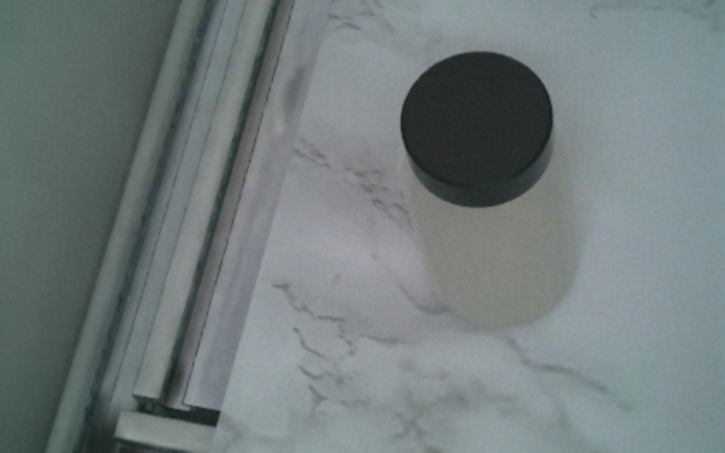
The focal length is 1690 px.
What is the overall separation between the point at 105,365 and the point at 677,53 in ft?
0.77

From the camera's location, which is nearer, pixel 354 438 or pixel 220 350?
pixel 354 438

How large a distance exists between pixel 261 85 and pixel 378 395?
14.1cm

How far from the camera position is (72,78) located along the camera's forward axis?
1.923ft

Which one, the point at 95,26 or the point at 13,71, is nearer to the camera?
the point at 13,71

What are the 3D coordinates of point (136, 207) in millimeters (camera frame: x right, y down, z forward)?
(-85, -7, 634)

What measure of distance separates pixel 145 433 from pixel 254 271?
6.8 centimetres

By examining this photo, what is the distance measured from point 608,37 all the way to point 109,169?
191 millimetres

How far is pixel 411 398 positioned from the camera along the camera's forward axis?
1.790 feet

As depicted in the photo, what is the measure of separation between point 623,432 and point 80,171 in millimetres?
215

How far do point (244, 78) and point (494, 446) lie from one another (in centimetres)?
17.3

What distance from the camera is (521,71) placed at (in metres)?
0.47

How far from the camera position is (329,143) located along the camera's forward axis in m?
0.58

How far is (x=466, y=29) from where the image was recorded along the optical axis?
59.5 centimetres

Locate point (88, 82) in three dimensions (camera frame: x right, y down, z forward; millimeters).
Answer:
(-97, -51, 600)

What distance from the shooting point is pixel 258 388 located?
55.5cm

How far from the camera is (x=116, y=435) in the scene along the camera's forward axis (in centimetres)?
57.4

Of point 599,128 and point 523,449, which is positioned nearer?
point 523,449

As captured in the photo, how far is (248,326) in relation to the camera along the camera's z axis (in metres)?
0.56

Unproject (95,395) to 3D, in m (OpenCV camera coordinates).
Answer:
(-0.097, 0.062, 0.616)

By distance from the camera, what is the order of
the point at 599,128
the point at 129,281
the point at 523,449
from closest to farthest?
the point at 523,449
the point at 599,128
the point at 129,281

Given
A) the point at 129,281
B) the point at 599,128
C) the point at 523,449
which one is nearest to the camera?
the point at 523,449

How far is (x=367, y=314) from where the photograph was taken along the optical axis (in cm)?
55.9
